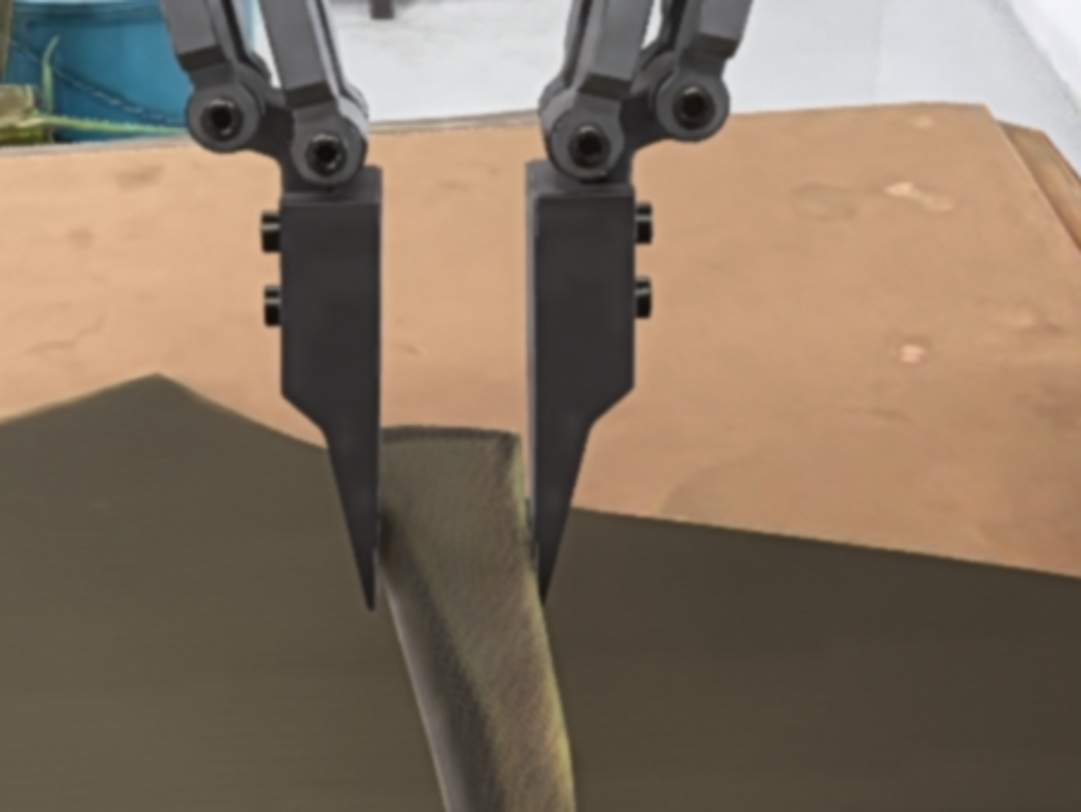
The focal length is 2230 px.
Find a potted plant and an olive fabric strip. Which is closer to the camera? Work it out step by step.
Potted plant: at (17, 121), depth ≈ 181.7 cm
Olive fabric strip: at (430, 546), depth ≈ 29.6 cm
Compare the depths: 29.6 < 181.7
Answer: olive fabric strip
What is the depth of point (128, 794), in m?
0.392
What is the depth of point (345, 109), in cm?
27.6
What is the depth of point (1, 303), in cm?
53.2
